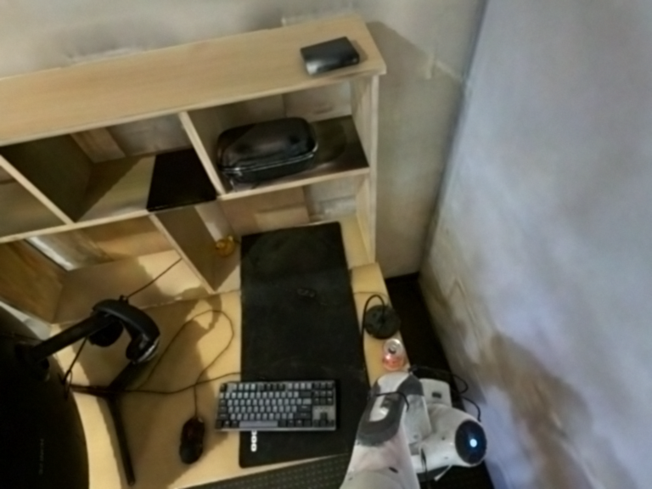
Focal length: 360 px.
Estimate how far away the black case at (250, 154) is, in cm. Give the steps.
Physical span ≈ 25.3 cm
Edges: (216, 165), (315, 135)
Span in pixels = √((315 - 216)² + (165 - 135)²) = 103 px
Depth = focal length · physical span / span in pixels = 360 · 25.3 / 103 = 88.4 cm
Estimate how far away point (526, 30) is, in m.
0.777
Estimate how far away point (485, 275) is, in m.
1.213
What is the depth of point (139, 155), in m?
1.056
